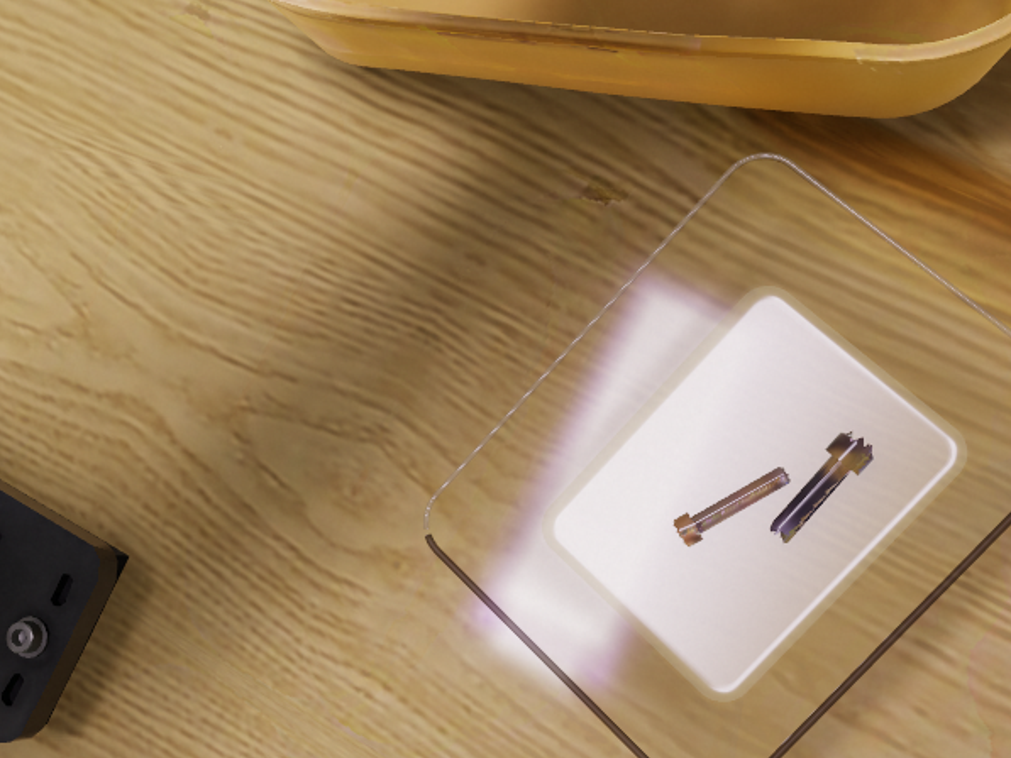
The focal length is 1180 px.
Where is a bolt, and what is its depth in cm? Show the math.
Location: (686, 523)
Opposite edges: (679, 535), (785, 471)
Size in the image = sqrt((785 - 679)**2 + (535 - 471)**2) = 124 px
Real size ~ 3.4 cm
Depth = focal length * real size / size in the image = 1180 * 3.4 / 124 = 32.4 cm
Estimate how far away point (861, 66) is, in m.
0.290
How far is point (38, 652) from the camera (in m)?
0.366
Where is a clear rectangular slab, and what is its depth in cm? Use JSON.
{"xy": [830, 332], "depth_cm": 33.5}
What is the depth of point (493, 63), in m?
0.348
